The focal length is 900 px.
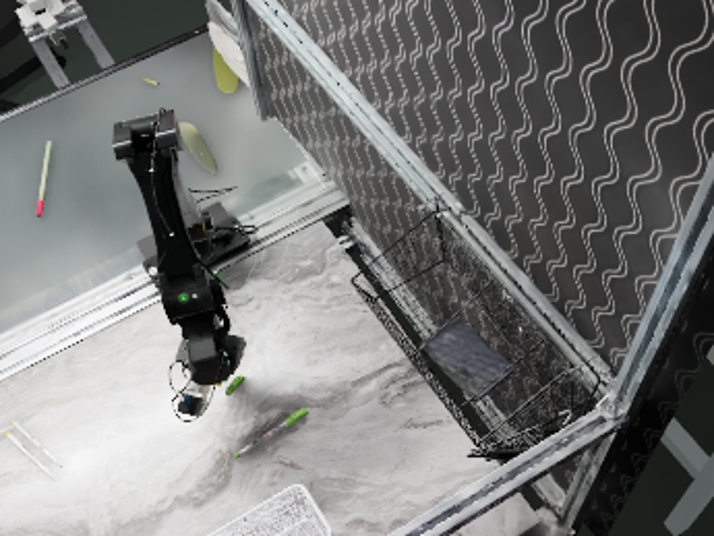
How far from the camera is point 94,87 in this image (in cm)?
198.6

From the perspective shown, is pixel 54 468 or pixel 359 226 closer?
pixel 54 468

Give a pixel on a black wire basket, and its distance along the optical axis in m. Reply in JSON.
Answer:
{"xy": [499, 454], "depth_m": 1.100}

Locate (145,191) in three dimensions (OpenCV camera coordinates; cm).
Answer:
(-30.2, -10.9, 128.3)

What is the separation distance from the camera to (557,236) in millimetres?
1046

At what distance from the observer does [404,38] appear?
3.712ft

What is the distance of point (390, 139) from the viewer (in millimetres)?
1331

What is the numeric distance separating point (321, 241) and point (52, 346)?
1.750ft

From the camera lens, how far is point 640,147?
82.0cm

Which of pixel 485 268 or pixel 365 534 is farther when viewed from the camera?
pixel 365 534

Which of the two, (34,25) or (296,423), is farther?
(34,25)

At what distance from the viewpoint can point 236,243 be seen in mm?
1694

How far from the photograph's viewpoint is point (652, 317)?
889 mm

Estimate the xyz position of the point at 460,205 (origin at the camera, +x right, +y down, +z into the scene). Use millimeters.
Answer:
(143, -86, 1242)

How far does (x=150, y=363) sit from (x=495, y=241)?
2.310ft

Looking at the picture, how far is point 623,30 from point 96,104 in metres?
1.443

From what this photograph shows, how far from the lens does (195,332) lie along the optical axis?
1.323m

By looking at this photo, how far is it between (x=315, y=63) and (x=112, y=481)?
2.483ft
